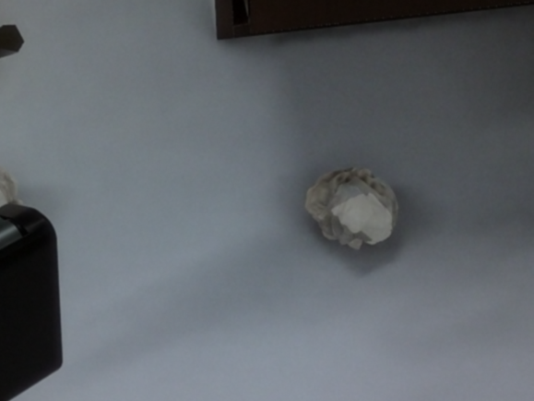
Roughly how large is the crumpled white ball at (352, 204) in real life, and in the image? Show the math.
Physical size ≈ 3.9 cm
Opposite edges: (329, 171), (378, 242)
Size in pixels = √((378 − 329)² + (242 − 171)²) = 86 px
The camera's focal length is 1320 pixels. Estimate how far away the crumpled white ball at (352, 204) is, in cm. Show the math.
Distance from the camera = focal length × physical size / size in pixels = 1320 × 3.9 / 86 = 59.9 cm
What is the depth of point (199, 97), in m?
0.663
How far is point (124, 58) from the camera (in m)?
0.690
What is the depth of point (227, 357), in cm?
54.1
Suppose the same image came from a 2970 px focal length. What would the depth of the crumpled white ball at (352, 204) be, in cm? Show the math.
Distance from the camera = focal length × physical size / size in pixels = 2970 × 3.9 / 86 = 134.7 cm
